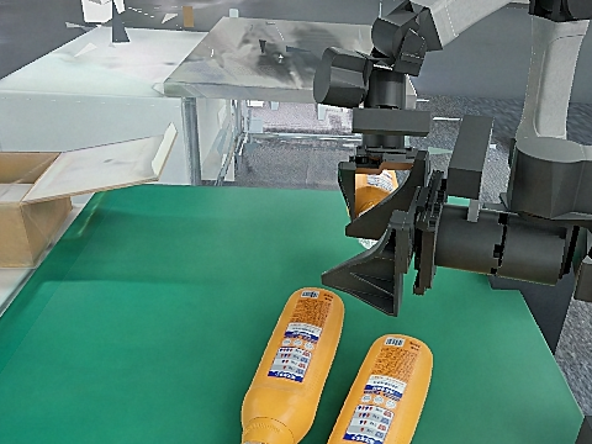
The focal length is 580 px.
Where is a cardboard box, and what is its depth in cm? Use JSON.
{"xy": [41, 186], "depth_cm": 96.0}
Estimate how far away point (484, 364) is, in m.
0.816
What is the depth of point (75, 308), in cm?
86.4
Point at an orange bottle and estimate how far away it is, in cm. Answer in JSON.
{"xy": [384, 381], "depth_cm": 67.7}
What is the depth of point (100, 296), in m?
0.894
